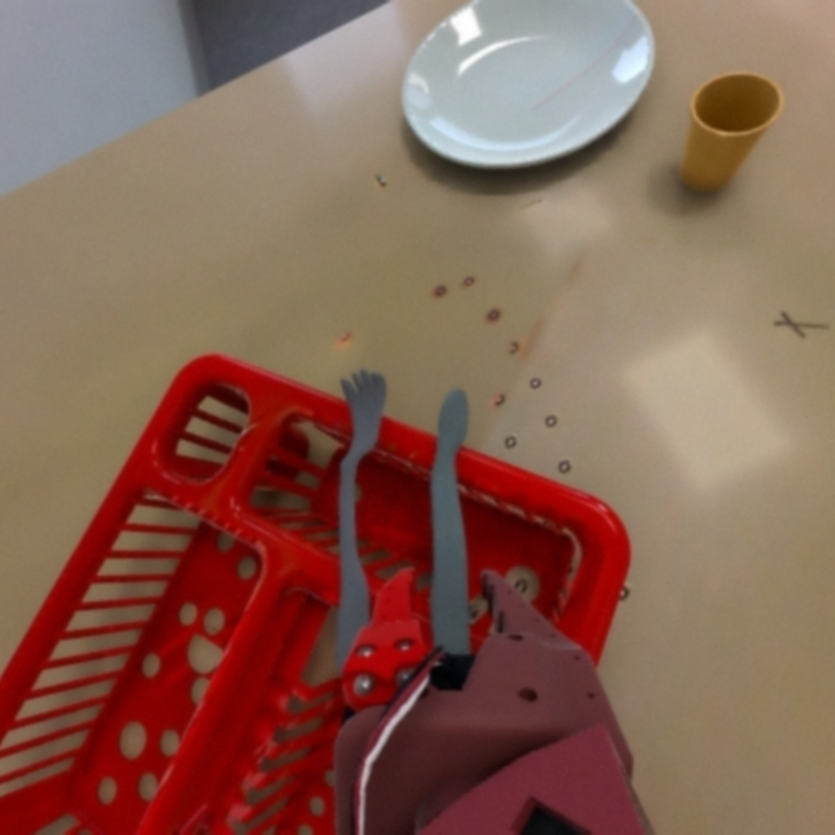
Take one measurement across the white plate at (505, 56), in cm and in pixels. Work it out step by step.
Physical span ≈ 19.4 cm
Opposite edges: (403, 84), (646, 84)
Span in pixels = 646 - 403 = 243 px
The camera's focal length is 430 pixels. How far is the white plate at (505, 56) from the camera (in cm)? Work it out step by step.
Depth = focal length · physical span / span in pixels = 430 · 19.4 / 243 = 34.3 cm
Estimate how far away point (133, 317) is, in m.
0.374
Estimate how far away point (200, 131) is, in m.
0.430
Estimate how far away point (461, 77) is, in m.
0.373
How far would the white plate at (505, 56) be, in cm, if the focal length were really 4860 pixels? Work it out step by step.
Depth = focal length · physical span / span in pixels = 4860 · 19.4 / 243 = 388.0 cm
